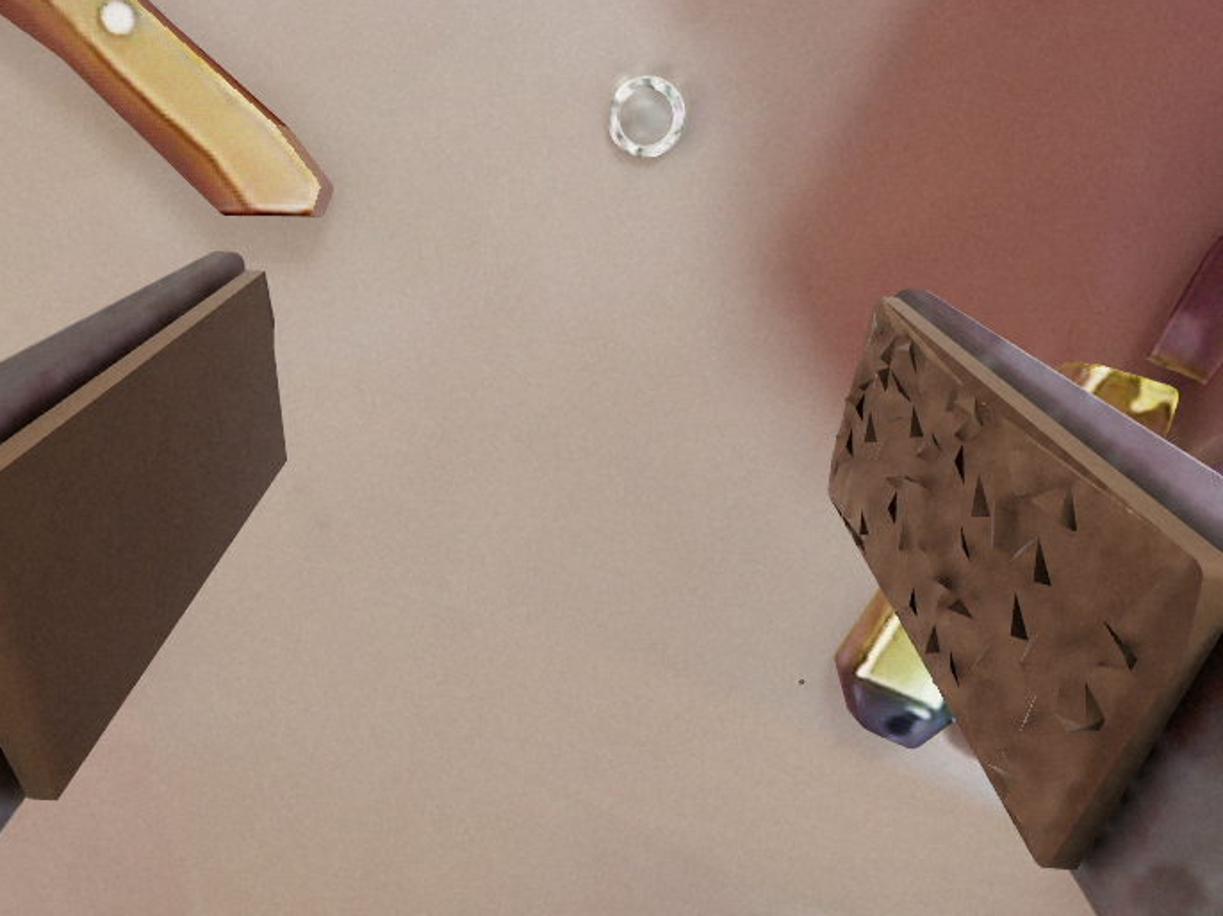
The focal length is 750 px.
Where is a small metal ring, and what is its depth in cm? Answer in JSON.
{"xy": [612, 109], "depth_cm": 21.5}
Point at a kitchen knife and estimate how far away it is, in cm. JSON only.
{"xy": [239, 175], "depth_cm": 21.1}
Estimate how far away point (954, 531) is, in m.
0.063
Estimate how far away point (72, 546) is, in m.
0.051
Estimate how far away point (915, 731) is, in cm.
24.7
